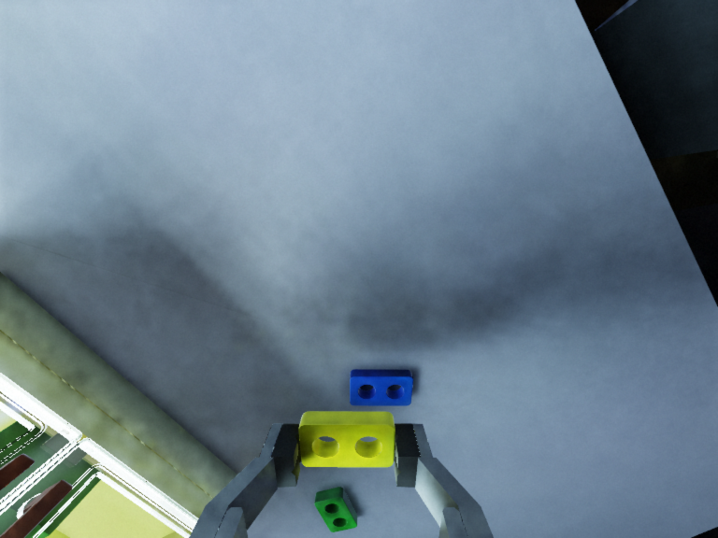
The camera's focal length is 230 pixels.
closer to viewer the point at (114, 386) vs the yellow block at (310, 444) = the yellow block at (310, 444)
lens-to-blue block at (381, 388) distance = 0.16 meters
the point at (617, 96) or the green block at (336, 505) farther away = the green block at (336, 505)
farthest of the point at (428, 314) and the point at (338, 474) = the point at (338, 474)
